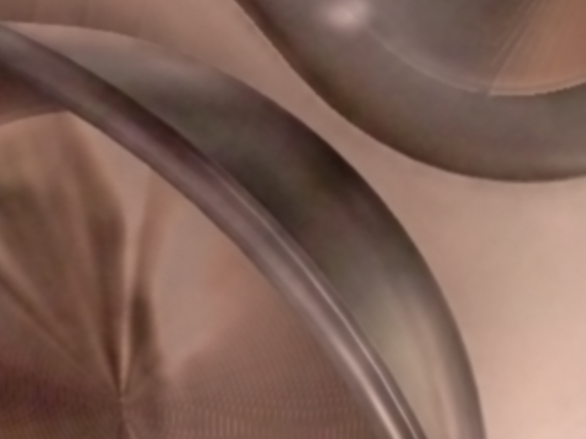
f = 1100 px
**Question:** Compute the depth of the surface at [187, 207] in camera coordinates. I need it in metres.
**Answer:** 0.139

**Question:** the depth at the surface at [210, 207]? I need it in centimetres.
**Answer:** 8.4

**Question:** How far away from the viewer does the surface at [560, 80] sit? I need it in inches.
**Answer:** 5.3

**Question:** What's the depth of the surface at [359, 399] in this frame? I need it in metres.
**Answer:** 0.084

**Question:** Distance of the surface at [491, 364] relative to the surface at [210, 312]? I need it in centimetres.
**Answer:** 4.3

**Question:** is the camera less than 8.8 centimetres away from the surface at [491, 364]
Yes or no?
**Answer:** no

